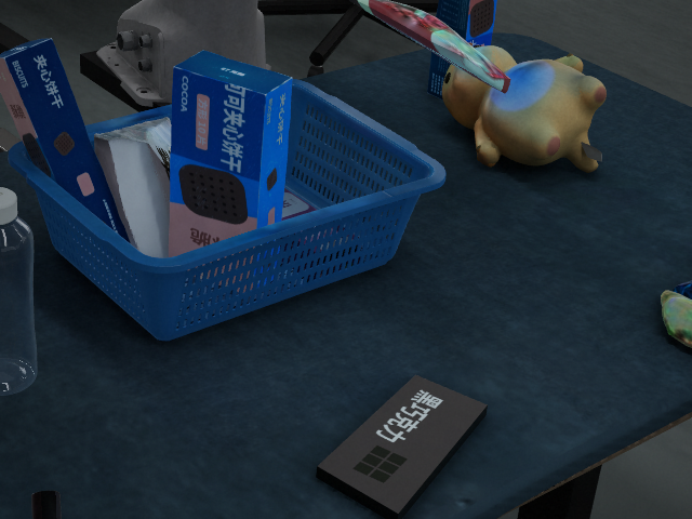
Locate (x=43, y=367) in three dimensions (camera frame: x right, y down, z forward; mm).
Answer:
(-256, 91, 1214)

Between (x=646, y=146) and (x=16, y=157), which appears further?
(x=646, y=146)

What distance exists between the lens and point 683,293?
54.63 inches

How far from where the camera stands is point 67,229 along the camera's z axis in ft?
4.282

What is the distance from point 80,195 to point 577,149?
1.915ft

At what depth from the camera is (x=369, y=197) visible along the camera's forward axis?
1301 millimetres

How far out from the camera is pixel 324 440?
1.161m

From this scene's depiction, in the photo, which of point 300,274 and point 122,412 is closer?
point 122,412

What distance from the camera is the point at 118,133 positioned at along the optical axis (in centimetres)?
132.5

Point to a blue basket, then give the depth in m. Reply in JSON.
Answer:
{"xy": [164, 290], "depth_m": 1.208}

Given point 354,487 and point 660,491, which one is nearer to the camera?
point 354,487

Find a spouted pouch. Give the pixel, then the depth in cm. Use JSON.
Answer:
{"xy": [412, 27], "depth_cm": 120.2}

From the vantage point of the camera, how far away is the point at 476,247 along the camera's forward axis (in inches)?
57.29

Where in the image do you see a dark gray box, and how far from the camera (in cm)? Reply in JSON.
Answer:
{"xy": [383, 474], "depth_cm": 111.1}

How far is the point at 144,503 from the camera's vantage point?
1077 mm

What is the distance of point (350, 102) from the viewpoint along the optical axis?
1.734 metres

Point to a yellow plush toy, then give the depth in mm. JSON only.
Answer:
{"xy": [567, 107], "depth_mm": 1559}

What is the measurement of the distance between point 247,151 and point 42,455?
1.061 ft

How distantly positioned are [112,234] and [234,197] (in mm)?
130

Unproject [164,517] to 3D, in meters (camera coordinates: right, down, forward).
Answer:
(-0.135, 0.192, 1.065)

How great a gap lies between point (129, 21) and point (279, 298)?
1.682ft
